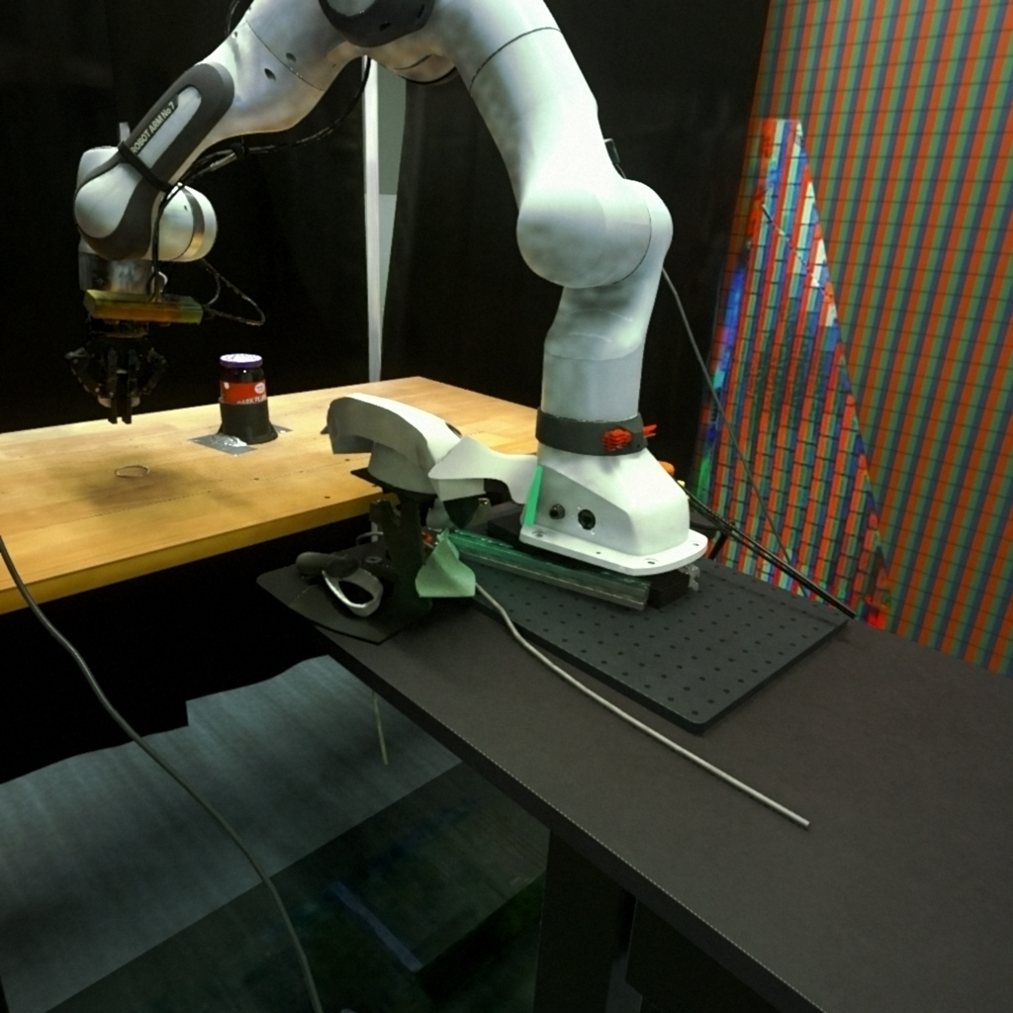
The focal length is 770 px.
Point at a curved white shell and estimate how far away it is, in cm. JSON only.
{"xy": [440, 450], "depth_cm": 70.9}
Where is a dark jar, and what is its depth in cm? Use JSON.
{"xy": [232, 388], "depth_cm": 127.1}
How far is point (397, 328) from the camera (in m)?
1.939
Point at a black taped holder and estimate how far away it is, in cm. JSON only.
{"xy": [244, 426], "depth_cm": 129.2}
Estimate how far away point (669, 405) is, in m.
1.612
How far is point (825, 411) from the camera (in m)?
1.465
